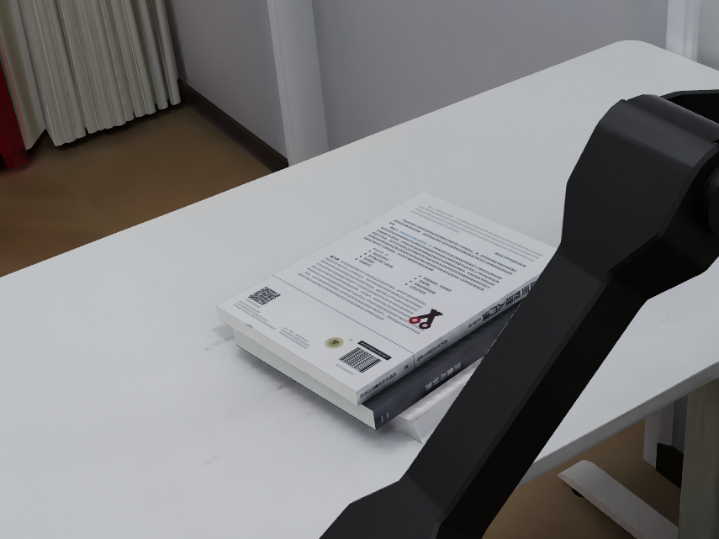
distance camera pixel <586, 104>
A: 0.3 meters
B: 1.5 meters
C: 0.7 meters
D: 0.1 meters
B
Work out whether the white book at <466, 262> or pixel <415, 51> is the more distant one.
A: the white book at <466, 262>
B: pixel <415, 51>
B
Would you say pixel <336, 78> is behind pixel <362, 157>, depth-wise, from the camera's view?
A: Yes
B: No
A
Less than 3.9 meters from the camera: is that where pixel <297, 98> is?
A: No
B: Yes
B
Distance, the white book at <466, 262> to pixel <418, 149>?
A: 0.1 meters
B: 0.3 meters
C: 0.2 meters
B
